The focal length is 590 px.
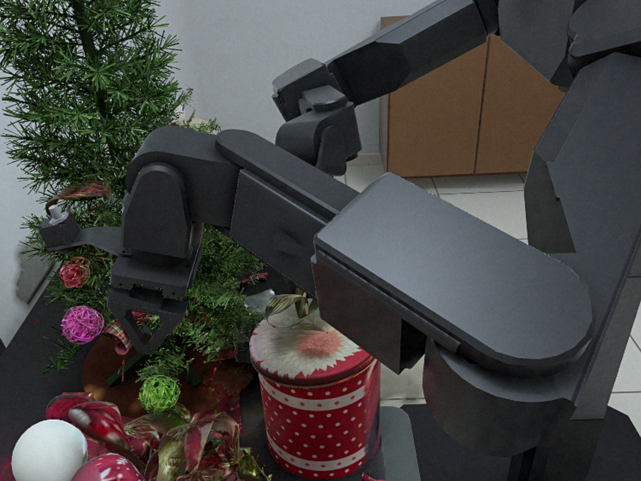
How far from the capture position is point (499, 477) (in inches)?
51.82

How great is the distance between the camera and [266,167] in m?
0.446

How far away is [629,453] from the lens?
4.459 feet

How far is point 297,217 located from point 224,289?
0.382 m

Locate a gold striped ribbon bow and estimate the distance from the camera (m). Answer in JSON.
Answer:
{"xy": [279, 302], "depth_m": 0.679}

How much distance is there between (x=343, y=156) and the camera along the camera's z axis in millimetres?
694

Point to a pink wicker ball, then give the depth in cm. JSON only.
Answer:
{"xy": [78, 320], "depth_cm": 69.0}

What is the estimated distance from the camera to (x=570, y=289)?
0.333 m

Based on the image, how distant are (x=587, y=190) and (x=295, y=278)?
8.41 inches

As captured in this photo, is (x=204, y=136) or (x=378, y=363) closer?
(x=204, y=136)

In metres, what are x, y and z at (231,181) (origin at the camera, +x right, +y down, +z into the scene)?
(-0.071, -0.047, 0.471)

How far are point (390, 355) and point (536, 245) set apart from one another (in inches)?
6.19

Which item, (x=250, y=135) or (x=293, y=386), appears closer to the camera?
(x=250, y=135)

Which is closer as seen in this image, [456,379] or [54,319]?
[456,379]

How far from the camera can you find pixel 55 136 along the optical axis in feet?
2.233

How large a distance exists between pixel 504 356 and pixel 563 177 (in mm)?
165

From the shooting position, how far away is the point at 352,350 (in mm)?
679

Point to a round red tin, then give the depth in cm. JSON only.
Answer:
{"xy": [329, 424], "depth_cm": 68.5}

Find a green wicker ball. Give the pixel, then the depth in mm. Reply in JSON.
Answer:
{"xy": [152, 393], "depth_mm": 712}

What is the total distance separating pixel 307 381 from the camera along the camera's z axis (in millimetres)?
647

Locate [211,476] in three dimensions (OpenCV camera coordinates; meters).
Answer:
(-0.111, 0.239, 0.584)
